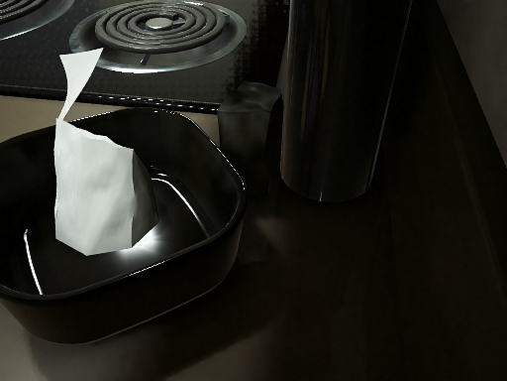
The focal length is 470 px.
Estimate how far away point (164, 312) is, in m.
0.239
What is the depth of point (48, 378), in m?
0.217
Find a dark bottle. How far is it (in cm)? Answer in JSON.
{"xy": [319, 166], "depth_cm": 29.1}
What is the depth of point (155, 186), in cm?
31.0
